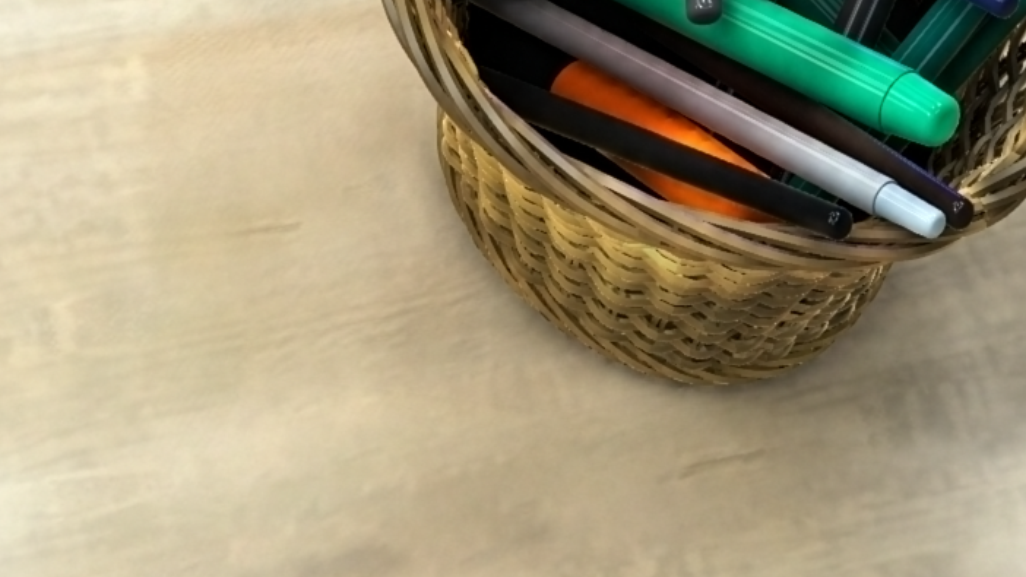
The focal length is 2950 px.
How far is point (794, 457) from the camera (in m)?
0.698
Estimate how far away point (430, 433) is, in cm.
68.5
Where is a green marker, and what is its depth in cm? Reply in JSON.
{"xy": [814, 46], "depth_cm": 63.2}
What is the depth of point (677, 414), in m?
0.699
